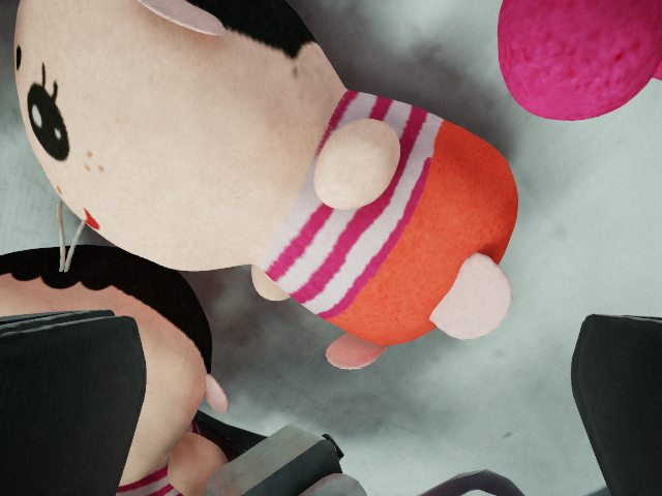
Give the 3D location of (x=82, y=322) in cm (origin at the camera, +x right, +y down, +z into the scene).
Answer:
(-2.8, 0.8, 7.3)

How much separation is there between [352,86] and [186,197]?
87 mm

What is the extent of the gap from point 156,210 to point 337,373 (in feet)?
0.601

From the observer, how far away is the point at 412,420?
354mm

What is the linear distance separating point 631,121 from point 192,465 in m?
0.244

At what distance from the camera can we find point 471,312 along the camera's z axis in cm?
20.7

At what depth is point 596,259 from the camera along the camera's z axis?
0.257 metres

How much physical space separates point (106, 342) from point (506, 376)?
262 mm

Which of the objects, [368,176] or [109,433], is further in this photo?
[368,176]

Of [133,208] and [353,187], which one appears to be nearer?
[353,187]

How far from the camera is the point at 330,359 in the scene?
24.0 cm

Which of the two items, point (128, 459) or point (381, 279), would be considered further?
point (128, 459)

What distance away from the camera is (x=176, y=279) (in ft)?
0.969

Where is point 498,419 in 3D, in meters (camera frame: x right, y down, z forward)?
(0.085, 0.087, 0.332)

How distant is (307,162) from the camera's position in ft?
0.652

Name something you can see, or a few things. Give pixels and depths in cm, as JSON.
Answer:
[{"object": "boy stuffed toy", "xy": [167, 162], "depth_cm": 18.1}]

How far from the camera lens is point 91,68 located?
0.172 meters

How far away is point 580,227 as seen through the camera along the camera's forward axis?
25.0 centimetres
